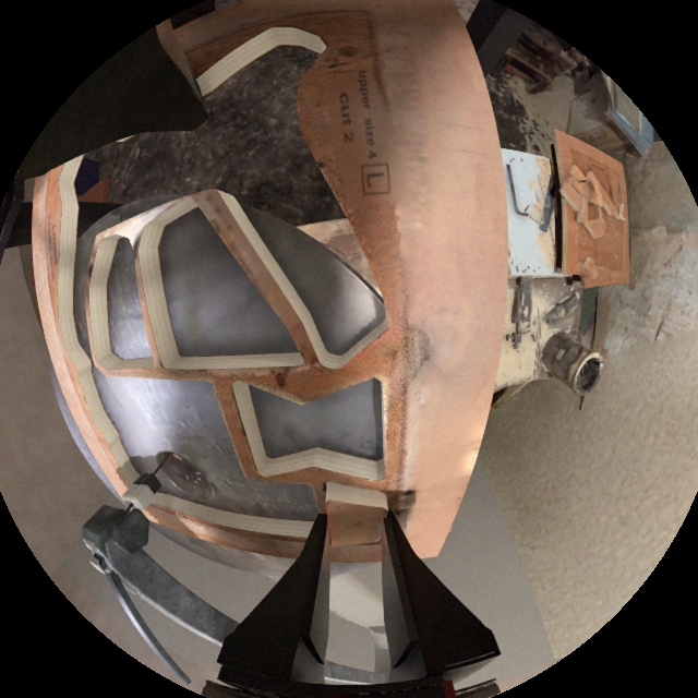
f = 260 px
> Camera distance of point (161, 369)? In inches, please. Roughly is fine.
roughly 3 in
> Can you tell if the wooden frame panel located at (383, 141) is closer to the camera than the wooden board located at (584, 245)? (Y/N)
Y
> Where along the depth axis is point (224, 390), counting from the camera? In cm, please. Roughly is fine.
roughly 9 cm
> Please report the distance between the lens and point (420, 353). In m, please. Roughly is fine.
roughly 0.08 m
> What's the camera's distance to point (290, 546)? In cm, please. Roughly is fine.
roughly 13 cm
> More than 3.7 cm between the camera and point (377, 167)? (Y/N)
Y
